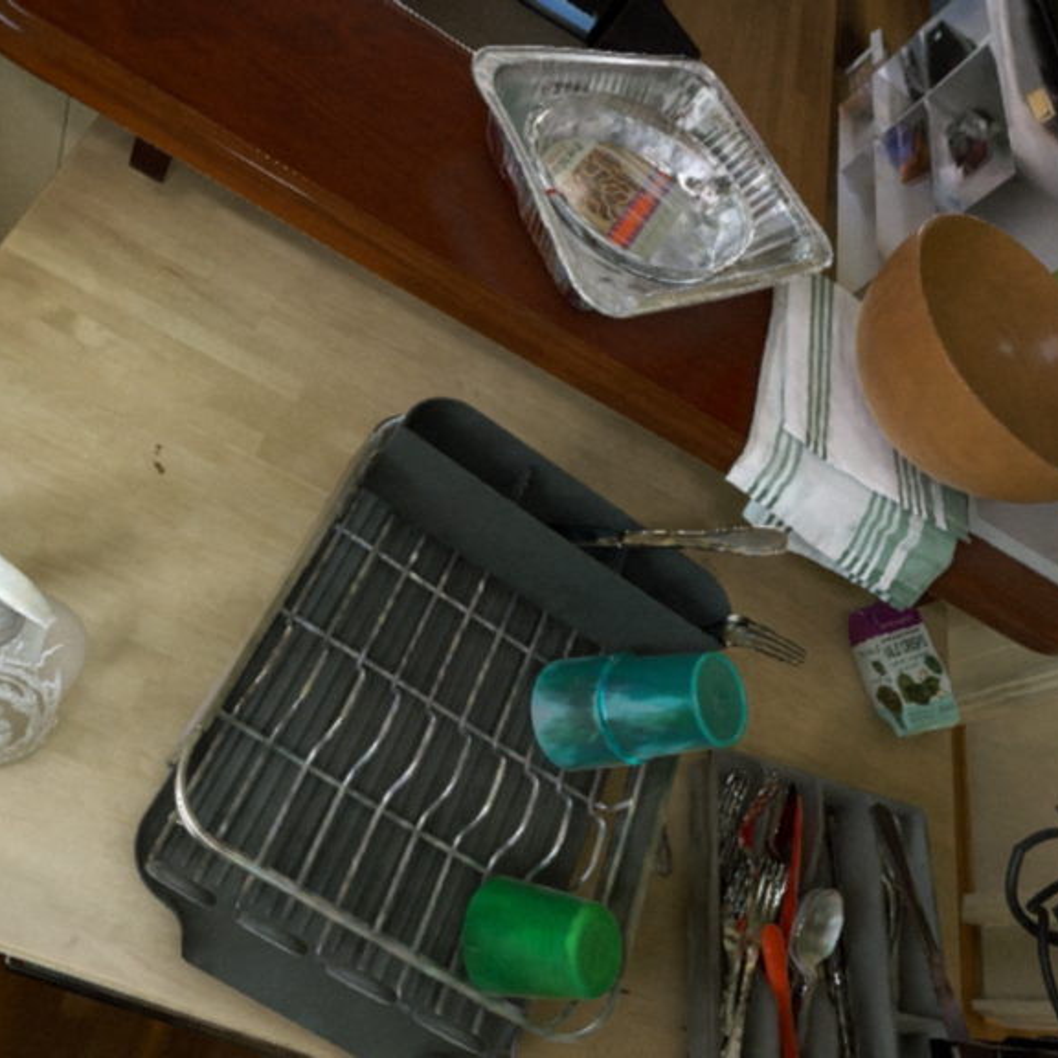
Q1. The wooden bowl and the knife seen at x=908, y=888: which is further from the camera?
A1. wooden bowl

Q2. I'm about to grab the teal cup seen at x=627, y=722. How wide is it in cm? Just the number.
A2. 8.1

Q3. How long is the teal cup seen at x=627, y=722 in actual size in cm? Just the number.
A3. 15.5

Q4. Estimate the true distance between the knife seen at x=908, y=888 and the teal cup seen at x=627, y=722. Give it in cm. Just the number.
A4. 29.5

Q5. Say the depth of the teal cup seen at x=627, y=722. Give it in cm. Just the number.
A5. 65.7

